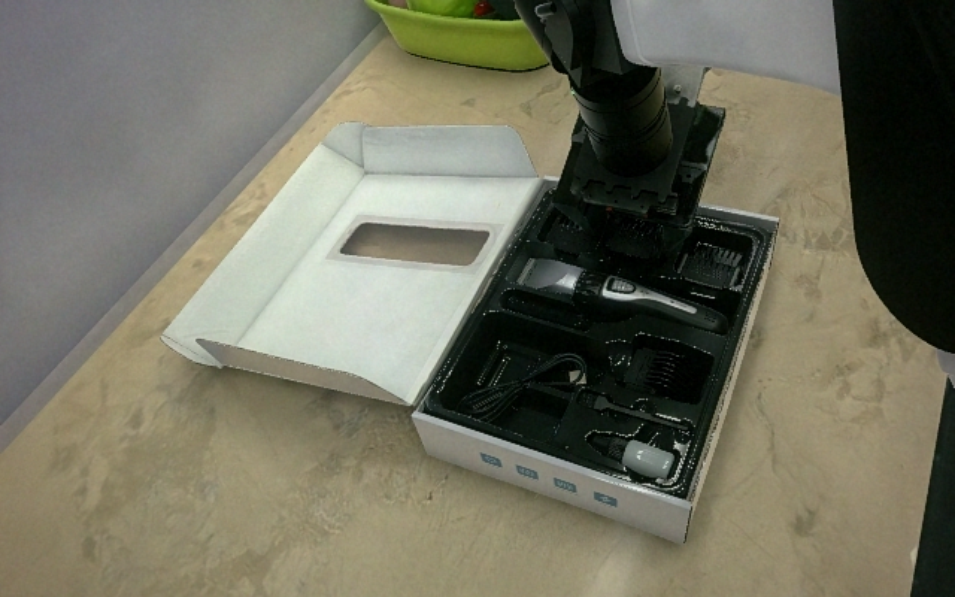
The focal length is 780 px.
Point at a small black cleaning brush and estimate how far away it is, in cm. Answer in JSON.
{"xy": [590, 402], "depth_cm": 57.2}
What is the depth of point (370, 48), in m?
1.024
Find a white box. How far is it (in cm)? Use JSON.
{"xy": [358, 238], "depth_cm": 75.0}
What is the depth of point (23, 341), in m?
0.695
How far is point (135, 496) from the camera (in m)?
0.639
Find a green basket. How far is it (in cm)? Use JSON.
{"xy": [485, 36], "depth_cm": 89.0}
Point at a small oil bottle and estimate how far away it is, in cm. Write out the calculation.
Pixel: (637, 457)
Edge pixels: (625, 452), (669, 468)
Apparent size = √((669 − 625)² + (468 − 452)²) = 47 px
Actual size ≈ 3.1 cm
Depth = focal length × actual size / apparent size = 780 × 3.1 / 47 = 51.4 cm
